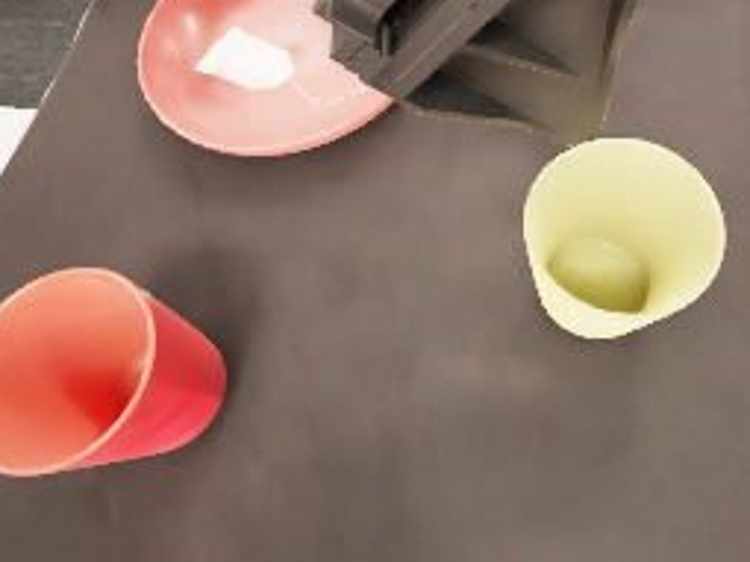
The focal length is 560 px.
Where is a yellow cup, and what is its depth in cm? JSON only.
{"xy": [630, 198], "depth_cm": 26.2}
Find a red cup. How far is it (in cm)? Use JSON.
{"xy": [66, 398], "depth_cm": 25.4}
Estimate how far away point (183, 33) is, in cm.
38.1
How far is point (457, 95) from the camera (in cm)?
15.1
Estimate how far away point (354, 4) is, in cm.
11.2
